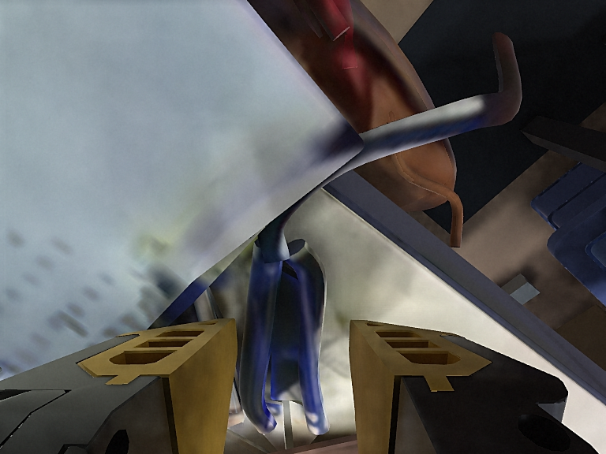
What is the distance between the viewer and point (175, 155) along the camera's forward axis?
80 millimetres

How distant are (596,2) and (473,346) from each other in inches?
35.41

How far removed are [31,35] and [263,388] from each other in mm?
122

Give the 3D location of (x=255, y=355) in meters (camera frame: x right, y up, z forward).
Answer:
(-0.016, -0.044, 0.118)

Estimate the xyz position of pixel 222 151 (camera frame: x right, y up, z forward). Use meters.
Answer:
(-0.018, 0.017, 0.078)

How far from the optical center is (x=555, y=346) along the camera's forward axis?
134 millimetres

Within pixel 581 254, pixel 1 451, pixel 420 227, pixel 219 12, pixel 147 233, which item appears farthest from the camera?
pixel 581 254

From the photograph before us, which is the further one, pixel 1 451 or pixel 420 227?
pixel 420 227

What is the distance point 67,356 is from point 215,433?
0.130 feet

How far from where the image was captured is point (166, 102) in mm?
75

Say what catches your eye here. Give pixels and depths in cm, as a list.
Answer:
- blue thread snips (279, 324): 11.7 cm

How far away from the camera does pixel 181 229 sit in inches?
3.43

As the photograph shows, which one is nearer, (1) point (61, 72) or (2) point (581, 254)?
(1) point (61, 72)

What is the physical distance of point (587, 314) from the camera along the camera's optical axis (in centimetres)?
94.0

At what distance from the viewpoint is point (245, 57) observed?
0.232ft

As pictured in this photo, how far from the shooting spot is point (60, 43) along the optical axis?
0.07 meters

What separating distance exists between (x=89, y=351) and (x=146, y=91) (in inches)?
2.24

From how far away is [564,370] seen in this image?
121 mm
